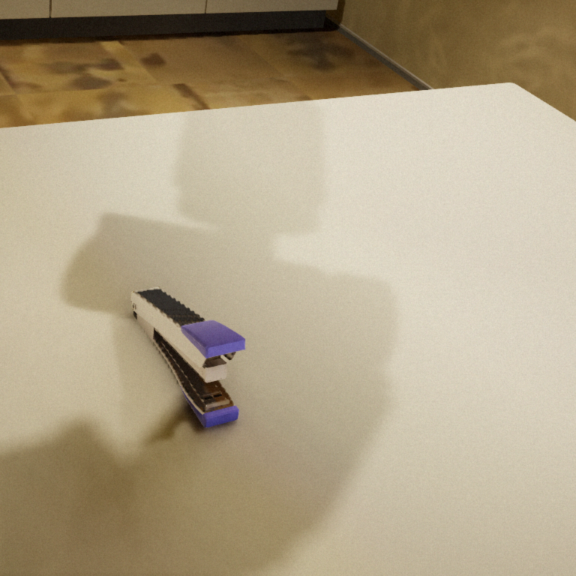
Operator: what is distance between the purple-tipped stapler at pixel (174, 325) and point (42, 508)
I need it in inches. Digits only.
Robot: 4.2
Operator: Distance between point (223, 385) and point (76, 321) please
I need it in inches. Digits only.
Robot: 3.3
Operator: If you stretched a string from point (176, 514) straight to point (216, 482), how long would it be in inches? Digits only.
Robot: 1.0
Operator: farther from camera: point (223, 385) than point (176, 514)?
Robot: yes
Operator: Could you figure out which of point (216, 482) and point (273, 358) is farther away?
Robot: point (273, 358)
